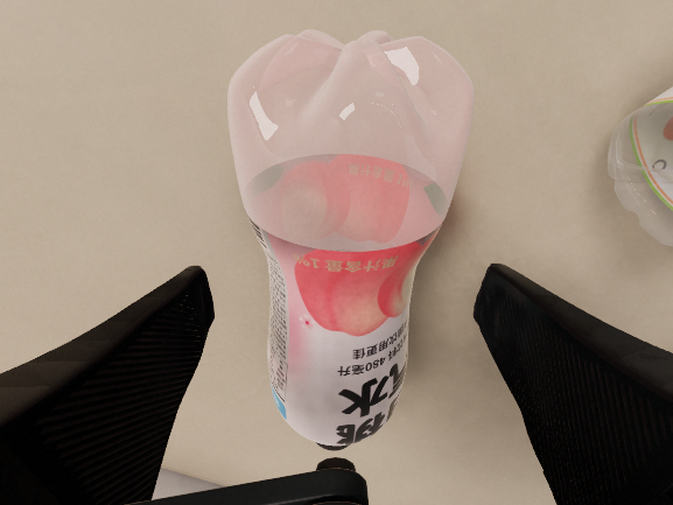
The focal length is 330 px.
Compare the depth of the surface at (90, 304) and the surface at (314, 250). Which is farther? the surface at (90, 304)
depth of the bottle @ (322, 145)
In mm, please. 66 mm
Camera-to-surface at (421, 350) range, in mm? 218 mm
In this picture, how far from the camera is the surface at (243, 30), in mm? 107 mm
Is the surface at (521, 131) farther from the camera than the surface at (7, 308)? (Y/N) N
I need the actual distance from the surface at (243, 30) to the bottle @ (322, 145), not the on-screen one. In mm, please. 73 mm
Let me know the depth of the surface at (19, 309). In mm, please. 189 mm
